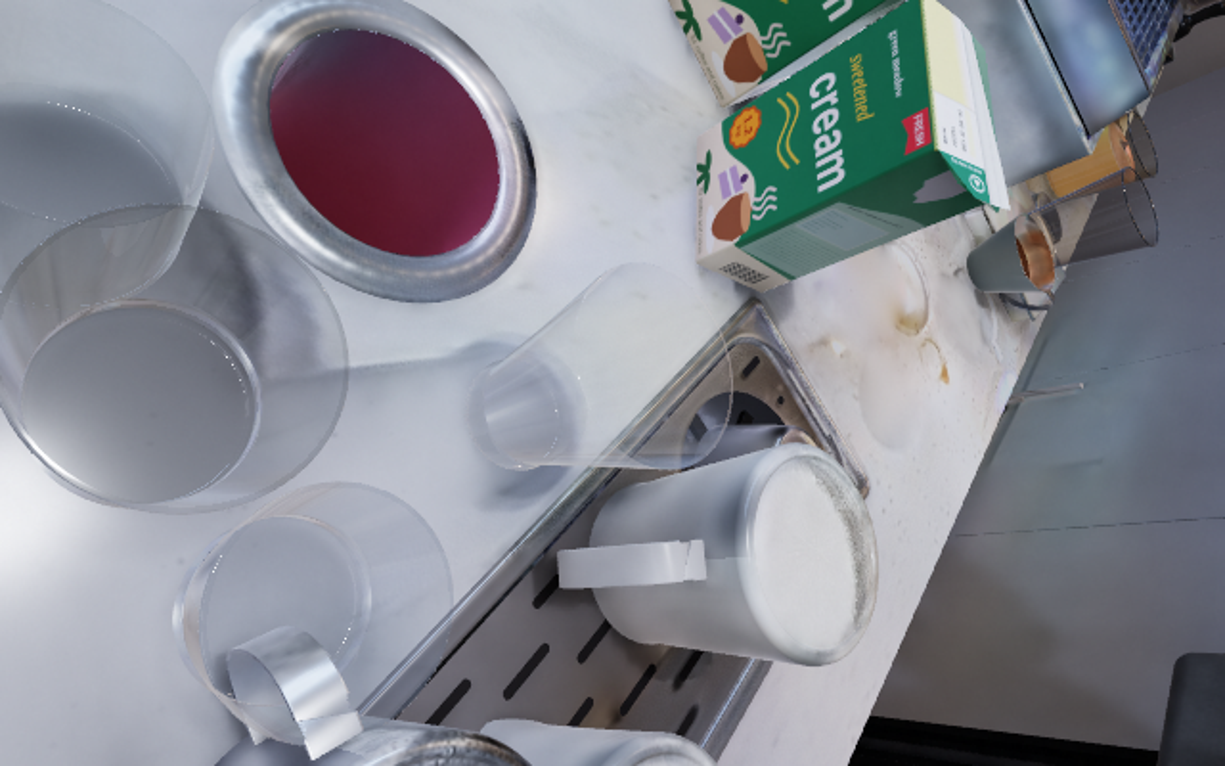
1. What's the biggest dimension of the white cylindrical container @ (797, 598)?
Around 13.3 centimetres.
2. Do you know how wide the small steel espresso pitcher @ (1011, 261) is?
Around 7.0 centimetres.
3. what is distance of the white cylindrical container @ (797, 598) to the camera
Around 30.9 centimetres.
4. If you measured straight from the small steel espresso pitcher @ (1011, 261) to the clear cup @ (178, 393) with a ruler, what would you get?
Around 64.4 centimetres.
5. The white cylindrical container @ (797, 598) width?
Around 8.4 centimetres.
